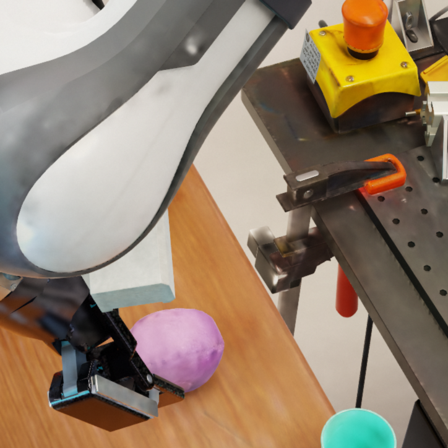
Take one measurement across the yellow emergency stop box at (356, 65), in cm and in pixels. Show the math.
Physical span: about 9.0 cm
Edges: (336, 24), (384, 121)
Span in pixels = sqrt((384 - 336)^2 + (121 - 24)^2) = 108 px
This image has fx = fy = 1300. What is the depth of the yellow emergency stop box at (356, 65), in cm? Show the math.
Distance from the camera = focal length * physical span / span in pixels = 1300 * 9.0 / 108 = 108.3 cm
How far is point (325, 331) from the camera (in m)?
1.89
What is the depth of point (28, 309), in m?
0.65
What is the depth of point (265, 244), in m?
1.10
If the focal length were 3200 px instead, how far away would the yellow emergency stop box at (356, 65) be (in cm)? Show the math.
Distance from the camera = focal length * physical span / span in pixels = 3200 * 9.0 / 108 = 266.7 cm
